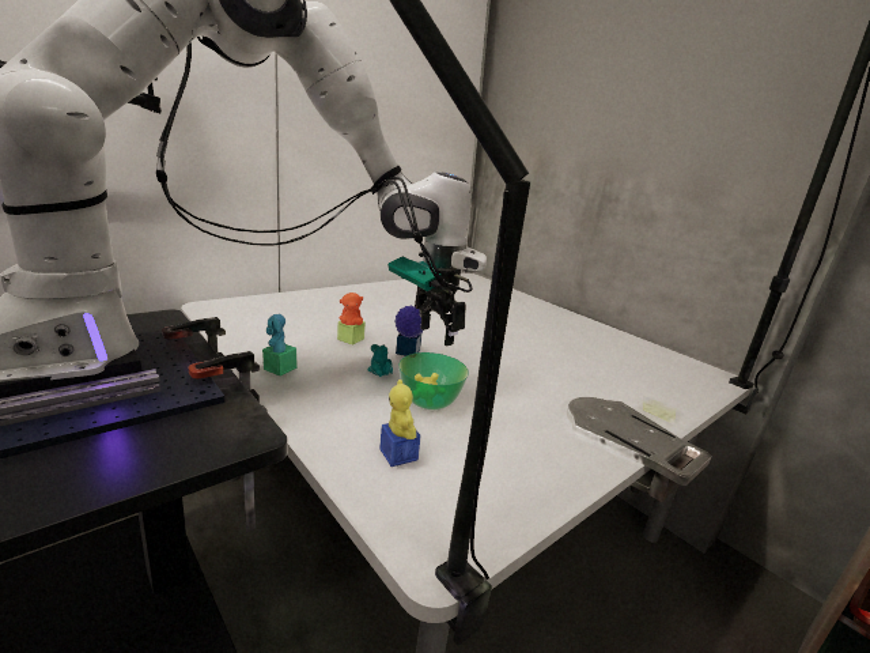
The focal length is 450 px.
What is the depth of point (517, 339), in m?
1.41
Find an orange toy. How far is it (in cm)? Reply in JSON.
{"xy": [350, 298], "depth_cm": 120.7}
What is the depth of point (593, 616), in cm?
123.6
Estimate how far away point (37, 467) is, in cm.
54.9
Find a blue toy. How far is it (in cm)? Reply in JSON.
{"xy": [273, 324], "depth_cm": 98.4}
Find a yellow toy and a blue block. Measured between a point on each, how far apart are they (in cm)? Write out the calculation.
Yellow toy: pixel (397, 425), depth: about 77.8 cm
Blue block: pixel (389, 445), depth: about 78.5 cm
Difference across the image: about 4.0 cm
Depth difference = 78.5 - 77.8 = 0.7 cm
Total distance = sqrt(difference across the image^2 + depth difference^2) = sqrt(4.0^2 + 0.7^2) = 4.1 cm
